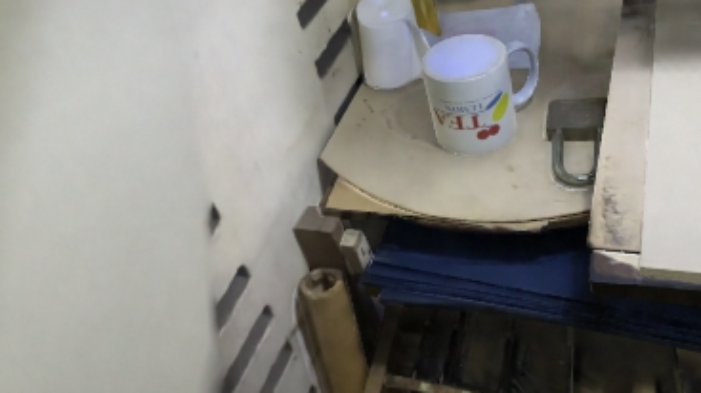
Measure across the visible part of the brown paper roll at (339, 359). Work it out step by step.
Actual size: about 5.2 cm
Endpoints: (319, 365), (364, 354)
Apparent size = sqrt((364 - 319)^2 + (365 - 354)^2) = 46 px
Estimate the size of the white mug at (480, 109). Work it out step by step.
Actual size: about 12.4 cm
Endpoints: (480, 34), (480, 154)
Apparent size = 154 - 34 = 120 px
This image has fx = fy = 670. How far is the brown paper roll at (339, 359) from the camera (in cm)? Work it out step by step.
Distance from the camera = focal length * actual size / apparent size = 670 * 5.2 / 46 = 75.7 cm
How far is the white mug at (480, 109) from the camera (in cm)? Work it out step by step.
Distance from the camera = focal length * actual size / apparent size = 670 * 12.4 / 120 = 69.2 cm
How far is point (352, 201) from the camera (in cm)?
70.0
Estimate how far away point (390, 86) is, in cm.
82.7
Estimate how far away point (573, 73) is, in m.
0.759
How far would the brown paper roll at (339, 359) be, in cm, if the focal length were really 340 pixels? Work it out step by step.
Distance from the camera = focal length * actual size / apparent size = 340 * 5.2 / 46 = 38.4 cm
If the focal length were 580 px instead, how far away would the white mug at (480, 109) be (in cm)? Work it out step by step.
Distance from the camera = focal length * actual size / apparent size = 580 * 12.4 / 120 = 59.9 cm
